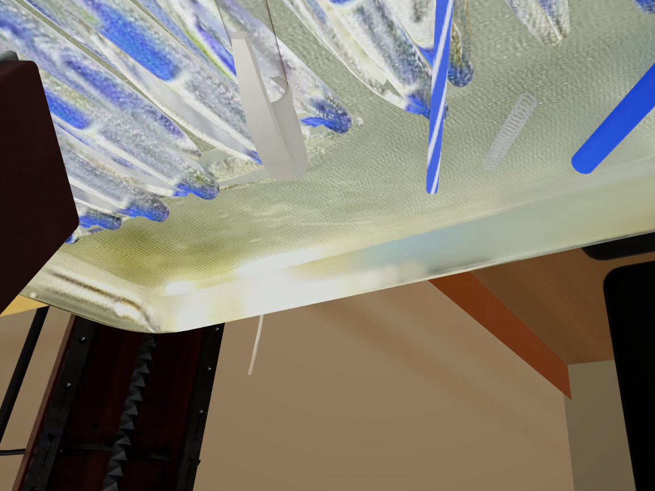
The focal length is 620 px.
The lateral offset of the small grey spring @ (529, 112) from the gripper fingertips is 26 millimetres to the right.
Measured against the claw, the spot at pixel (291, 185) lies left.
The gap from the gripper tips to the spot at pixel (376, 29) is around 51 millimetres.
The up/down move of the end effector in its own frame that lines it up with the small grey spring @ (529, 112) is 23 millimetres down.
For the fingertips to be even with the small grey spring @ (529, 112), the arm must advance 71 millimetres.
